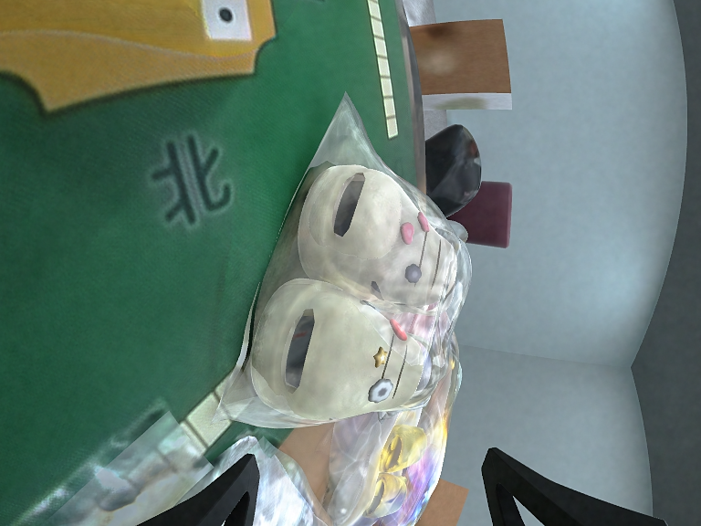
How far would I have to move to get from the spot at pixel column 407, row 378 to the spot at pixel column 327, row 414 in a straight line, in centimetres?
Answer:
8.7 cm
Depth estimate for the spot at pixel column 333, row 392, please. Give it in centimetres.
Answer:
20.6 cm
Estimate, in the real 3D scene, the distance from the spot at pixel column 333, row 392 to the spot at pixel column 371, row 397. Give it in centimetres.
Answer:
5.0 cm
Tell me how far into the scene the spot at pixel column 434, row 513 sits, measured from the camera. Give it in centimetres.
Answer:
76.6 cm
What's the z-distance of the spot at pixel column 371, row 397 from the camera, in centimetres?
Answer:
24.0 cm
